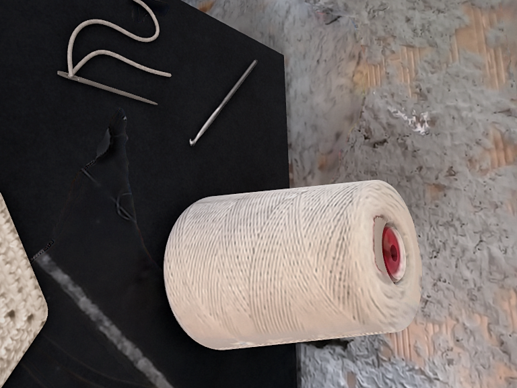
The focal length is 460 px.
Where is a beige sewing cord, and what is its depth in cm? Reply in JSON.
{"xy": [147, 7], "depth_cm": 39.1}
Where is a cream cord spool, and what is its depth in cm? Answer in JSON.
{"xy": [260, 252], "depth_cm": 29.6}
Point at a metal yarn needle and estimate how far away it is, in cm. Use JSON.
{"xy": [115, 90], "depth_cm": 35.3}
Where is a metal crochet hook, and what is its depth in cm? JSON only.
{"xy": [210, 120], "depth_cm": 42.7}
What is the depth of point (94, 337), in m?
0.31
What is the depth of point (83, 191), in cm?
32.3
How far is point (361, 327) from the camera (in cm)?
27.9
